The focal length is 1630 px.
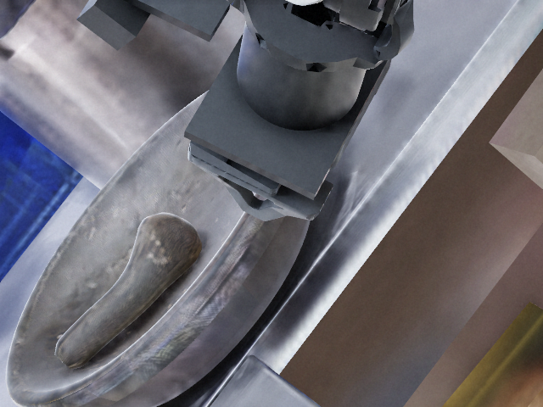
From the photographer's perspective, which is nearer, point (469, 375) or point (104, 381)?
point (104, 381)

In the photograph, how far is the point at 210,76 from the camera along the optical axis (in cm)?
154.2

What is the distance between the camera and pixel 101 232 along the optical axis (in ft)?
4.948

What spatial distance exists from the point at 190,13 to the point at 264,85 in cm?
5.5

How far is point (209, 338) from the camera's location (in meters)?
1.251

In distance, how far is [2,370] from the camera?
67.30 inches

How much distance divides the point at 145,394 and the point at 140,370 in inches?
1.63

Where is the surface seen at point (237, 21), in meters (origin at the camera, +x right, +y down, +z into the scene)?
(-0.032, -0.171, 1.536)

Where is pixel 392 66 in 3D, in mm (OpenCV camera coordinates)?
(106, -120, 1426)

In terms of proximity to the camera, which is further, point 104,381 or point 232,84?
point 104,381

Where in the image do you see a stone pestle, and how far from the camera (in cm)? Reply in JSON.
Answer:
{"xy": [138, 285], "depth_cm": 135.8}

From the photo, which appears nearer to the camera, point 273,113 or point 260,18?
point 260,18

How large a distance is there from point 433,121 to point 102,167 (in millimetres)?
444

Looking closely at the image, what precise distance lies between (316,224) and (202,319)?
6.14 inches

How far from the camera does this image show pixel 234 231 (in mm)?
1230

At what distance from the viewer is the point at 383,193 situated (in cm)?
130.2

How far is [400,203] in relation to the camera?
130.9 centimetres

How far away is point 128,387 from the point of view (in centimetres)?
125.4
